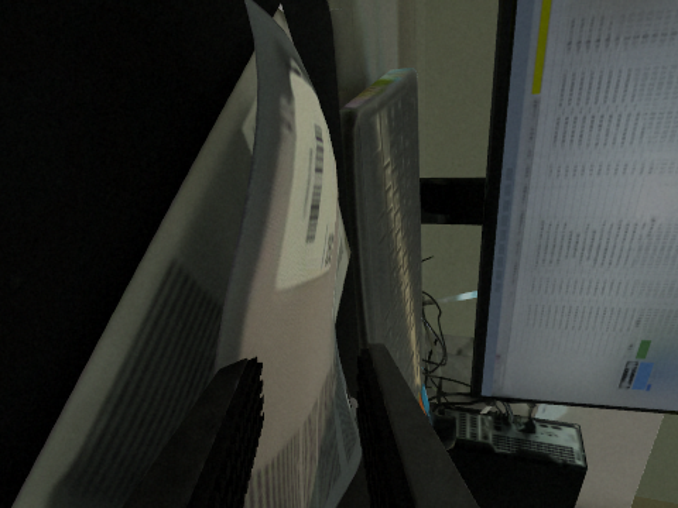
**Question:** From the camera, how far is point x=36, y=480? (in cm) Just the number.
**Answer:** 7.5

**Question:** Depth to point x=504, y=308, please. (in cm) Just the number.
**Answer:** 60.0

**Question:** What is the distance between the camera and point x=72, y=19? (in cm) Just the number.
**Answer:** 8.5

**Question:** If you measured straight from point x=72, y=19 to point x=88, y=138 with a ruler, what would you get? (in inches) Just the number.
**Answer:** 0.9

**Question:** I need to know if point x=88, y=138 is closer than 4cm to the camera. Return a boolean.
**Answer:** false

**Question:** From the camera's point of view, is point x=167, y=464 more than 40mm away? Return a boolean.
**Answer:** true

